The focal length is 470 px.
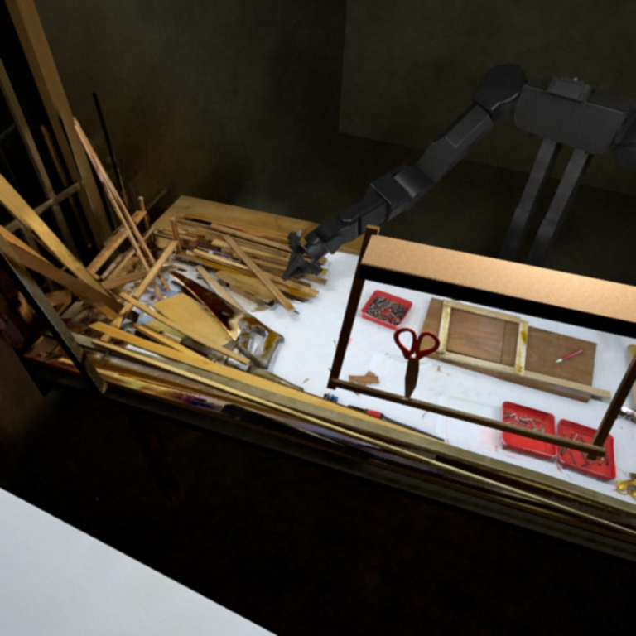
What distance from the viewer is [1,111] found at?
147.8 centimetres

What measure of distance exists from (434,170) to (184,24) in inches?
51.15

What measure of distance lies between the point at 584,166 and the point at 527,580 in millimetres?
1336

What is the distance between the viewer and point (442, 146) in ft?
4.48

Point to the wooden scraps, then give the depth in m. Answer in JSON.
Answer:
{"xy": [124, 267], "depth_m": 1.418}

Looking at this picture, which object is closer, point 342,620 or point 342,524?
point 342,620

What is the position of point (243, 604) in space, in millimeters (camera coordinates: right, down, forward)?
(-237, 905, 1484)

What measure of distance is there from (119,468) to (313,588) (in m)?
0.85

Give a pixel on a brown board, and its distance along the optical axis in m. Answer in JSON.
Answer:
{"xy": [472, 335], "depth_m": 1.258}

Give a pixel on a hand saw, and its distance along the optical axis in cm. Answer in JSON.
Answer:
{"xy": [238, 317], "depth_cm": 126.3}

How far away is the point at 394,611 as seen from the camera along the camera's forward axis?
4.870 feet

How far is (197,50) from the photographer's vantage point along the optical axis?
6.766 feet

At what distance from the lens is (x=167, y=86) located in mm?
1958

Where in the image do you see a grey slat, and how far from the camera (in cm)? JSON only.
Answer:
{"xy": [508, 468], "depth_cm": 93.7}

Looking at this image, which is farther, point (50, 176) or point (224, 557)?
point (50, 176)

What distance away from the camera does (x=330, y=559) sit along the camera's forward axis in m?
1.59

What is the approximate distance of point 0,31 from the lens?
4.605 ft

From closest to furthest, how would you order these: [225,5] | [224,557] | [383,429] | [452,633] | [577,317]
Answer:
[577,317] → [383,429] → [452,633] → [224,557] → [225,5]

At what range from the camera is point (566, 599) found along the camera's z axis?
1527 mm

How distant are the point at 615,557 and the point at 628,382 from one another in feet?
1.47

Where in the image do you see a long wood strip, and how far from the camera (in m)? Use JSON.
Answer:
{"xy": [273, 291], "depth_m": 1.318}

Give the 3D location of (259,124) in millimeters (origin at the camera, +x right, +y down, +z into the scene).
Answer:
(-344, -1139, 2762)
